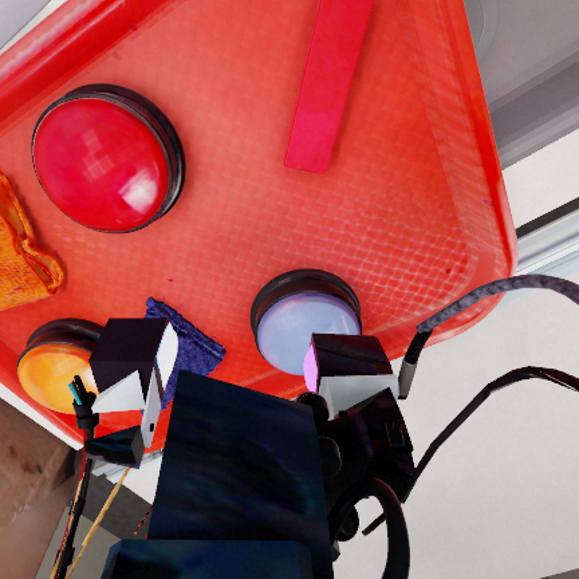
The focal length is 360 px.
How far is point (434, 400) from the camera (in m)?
0.338
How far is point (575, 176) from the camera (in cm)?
24.1
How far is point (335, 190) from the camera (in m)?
0.227
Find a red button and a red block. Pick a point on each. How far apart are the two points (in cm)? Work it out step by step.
Red button: pixel (122, 158), depth ≈ 18.2 cm
Red block: pixel (339, 62), depth ≈ 18.0 cm
Gap across the image ≈ 11.9 cm
Depth gap = 18.2 - 18.0 = 0.2 cm
Total distance = √(gap across the image² + depth gap²) = √(11.9² + 0.2²) = 11.9 cm
